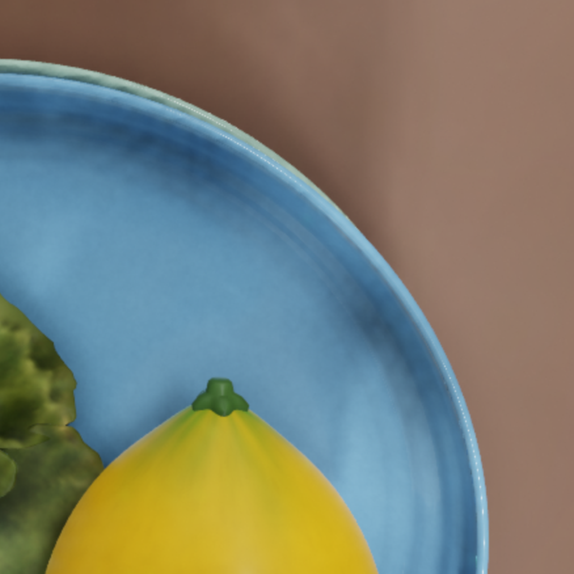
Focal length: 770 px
The range from the camera to point <267, 514> is 129 mm.
From point <267, 514> to point <440, 269> it is 96 mm.
Of point <184, 3> and point <496, 456>, the one sitting further away is point <496, 456>.
Measured from the camera, point <440, 269> is 203 mm away.
Out of point <129, 489> and point <493, 232>, closest to the camera is point <129, 489>.
A string stretched from point <184, 3> to point <496, 456> would measure 146 mm.
The camera sees point <51, 199> at a depth of 165 mm.
Going straight from point <51, 199> to point <493, 232> covers 111 mm.
